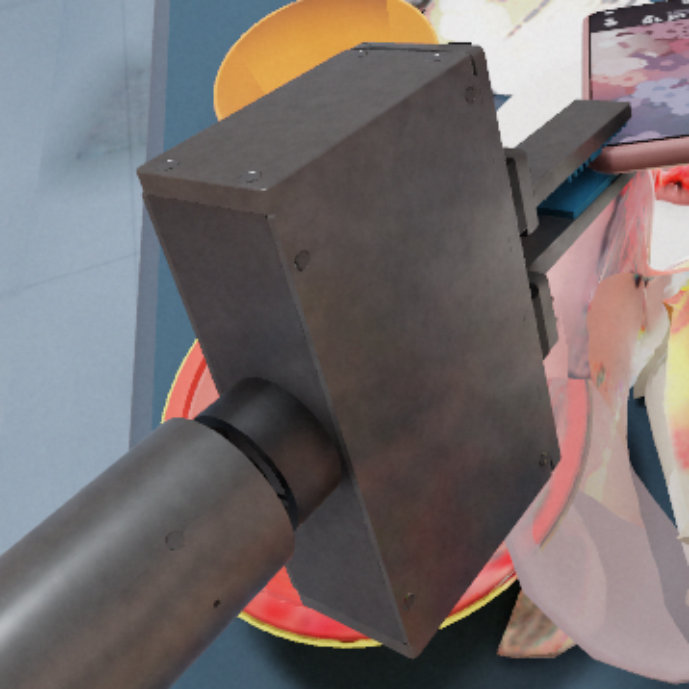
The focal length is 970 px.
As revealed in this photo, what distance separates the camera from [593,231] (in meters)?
0.437

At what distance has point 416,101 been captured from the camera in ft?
0.736

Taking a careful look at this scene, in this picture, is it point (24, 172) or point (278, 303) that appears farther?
point (24, 172)

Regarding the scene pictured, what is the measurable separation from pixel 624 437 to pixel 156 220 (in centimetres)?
39.1

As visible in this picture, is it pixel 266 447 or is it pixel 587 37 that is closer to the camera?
pixel 266 447

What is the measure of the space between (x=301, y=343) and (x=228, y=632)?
0.405m

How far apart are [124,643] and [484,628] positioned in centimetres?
38.2

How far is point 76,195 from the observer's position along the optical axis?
1829 millimetres

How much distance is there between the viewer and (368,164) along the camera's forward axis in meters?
0.217

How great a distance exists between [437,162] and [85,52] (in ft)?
6.433

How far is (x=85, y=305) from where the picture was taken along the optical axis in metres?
1.695

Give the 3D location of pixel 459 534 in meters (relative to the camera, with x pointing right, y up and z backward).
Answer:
(0.033, -0.052, -0.277)

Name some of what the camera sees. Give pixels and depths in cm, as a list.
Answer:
- smartphone [670, 74]: 36.2 cm

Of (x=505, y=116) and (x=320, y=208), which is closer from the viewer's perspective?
(x=320, y=208)

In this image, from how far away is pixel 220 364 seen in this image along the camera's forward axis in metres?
0.249

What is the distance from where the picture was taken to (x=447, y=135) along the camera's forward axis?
0.775 ft

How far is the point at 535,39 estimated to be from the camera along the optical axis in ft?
2.432

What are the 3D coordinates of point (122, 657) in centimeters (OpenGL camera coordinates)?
(-4.1, -5.7, -19.7)
